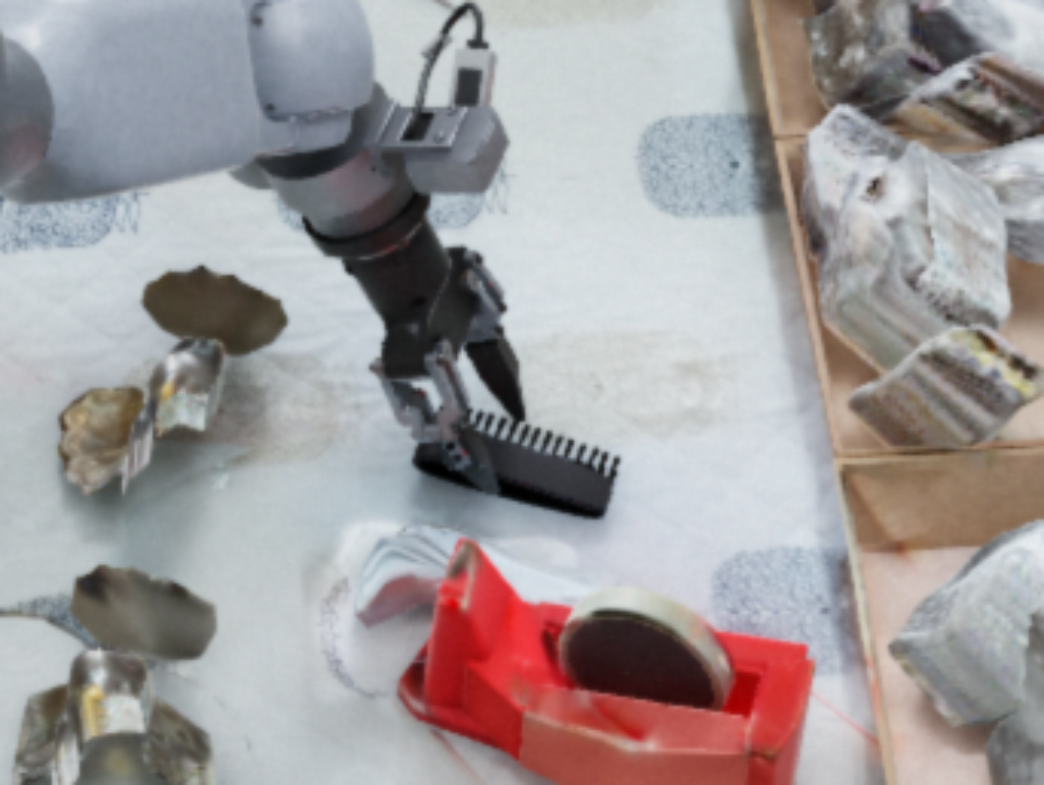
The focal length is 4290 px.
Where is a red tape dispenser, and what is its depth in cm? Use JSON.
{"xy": [499, 682], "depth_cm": 222.0}
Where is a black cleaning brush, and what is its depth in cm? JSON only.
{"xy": [578, 496], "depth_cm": 235.5}
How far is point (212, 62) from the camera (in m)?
2.047
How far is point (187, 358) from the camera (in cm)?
232.6
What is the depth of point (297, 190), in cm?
219.2
